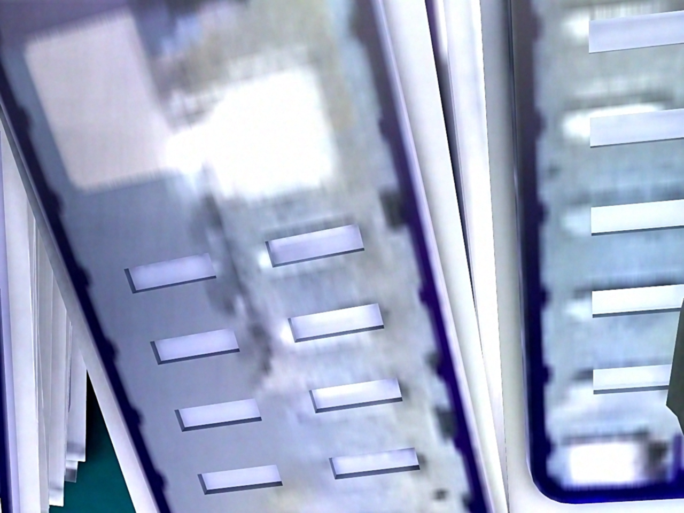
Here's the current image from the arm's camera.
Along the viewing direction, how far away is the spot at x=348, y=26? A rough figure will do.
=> ~5 in
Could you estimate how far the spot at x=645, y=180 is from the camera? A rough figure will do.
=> ~6 in
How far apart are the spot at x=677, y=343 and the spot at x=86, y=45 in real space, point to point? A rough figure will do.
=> ~4 in
